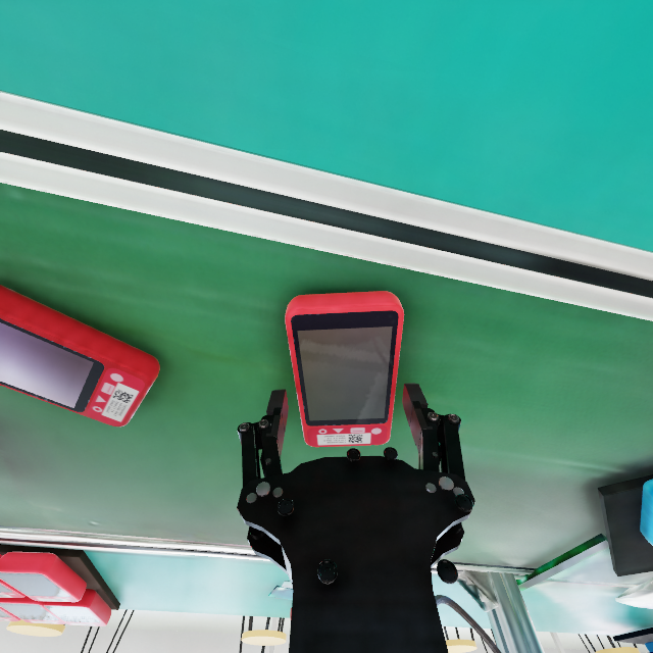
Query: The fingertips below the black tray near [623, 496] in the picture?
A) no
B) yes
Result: A)
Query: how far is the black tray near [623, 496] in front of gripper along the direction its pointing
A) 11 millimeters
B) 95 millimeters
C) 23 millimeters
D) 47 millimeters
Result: C)
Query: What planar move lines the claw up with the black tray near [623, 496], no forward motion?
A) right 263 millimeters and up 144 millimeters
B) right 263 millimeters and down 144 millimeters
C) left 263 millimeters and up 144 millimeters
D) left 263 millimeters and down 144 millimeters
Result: B)
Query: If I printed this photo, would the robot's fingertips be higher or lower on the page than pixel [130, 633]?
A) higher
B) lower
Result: A)
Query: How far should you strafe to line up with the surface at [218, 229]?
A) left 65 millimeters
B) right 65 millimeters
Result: A)
